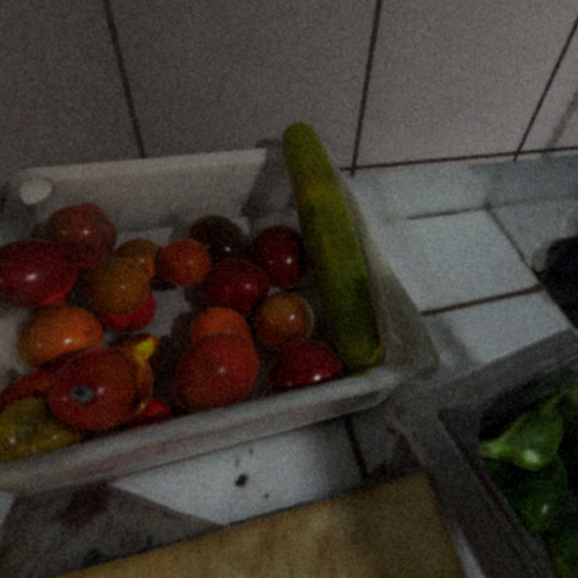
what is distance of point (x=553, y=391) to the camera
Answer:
Approximately 20.1 inches.
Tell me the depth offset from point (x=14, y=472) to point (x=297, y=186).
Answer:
The gap is 7.5 inches.
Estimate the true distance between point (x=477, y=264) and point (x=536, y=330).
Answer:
About 5.1 inches, straight-line.
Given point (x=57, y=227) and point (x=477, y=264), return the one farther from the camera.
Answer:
Looks like point (x=477, y=264).
